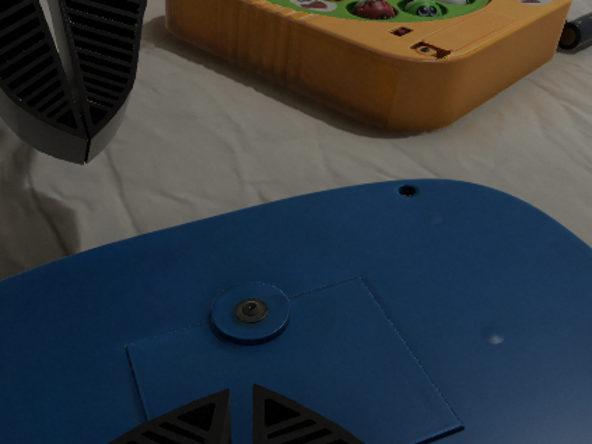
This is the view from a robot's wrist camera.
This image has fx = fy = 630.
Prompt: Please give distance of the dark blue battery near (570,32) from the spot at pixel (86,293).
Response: 306 millimetres.

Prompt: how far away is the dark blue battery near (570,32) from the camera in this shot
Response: 350 millimetres.

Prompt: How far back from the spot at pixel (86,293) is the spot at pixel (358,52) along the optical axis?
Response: 117 millimetres.

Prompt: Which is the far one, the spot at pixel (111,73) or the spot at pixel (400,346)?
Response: The spot at pixel (111,73).

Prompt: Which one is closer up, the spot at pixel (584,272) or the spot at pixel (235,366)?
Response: The spot at pixel (235,366).

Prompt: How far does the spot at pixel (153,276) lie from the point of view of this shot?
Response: 149 millimetres.

